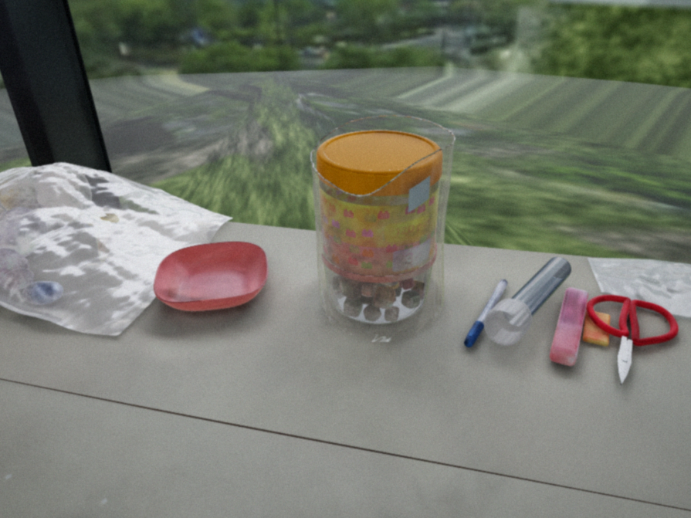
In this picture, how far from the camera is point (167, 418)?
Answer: around 54.8 centimeters
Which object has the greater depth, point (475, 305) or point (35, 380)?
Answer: point (475, 305)
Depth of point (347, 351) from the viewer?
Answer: around 62.6 centimeters
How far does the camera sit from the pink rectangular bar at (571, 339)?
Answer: around 60.2 centimeters
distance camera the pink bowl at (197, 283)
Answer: around 74.5 centimeters
